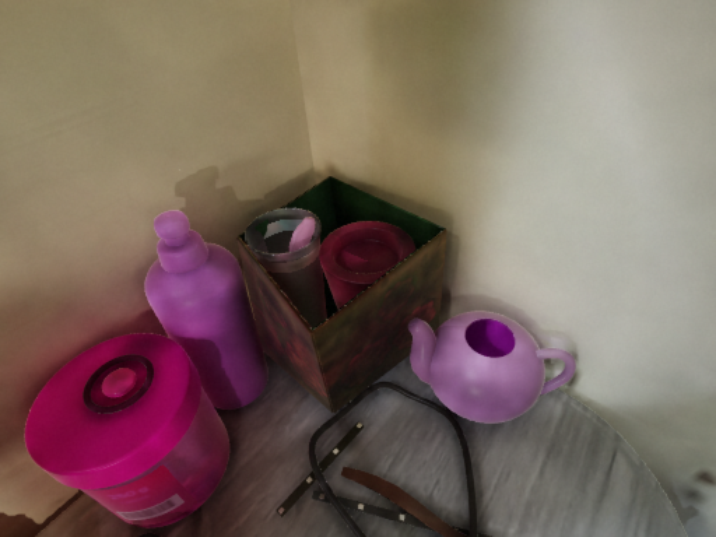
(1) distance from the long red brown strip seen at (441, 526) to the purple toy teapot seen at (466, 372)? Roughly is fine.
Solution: The 3D distance between the long red brown strip seen at (441, 526) and the purple toy teapot seen at (466, 372) comes to 10 cm.
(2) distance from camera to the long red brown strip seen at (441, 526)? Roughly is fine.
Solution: The long red brown strip seen at (441, 526) lies at roughly 27 cm from the camera.
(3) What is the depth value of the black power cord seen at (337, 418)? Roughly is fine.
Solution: From where the picture was taken, the black power cord seen at (337, 418) is about 31 cm away.
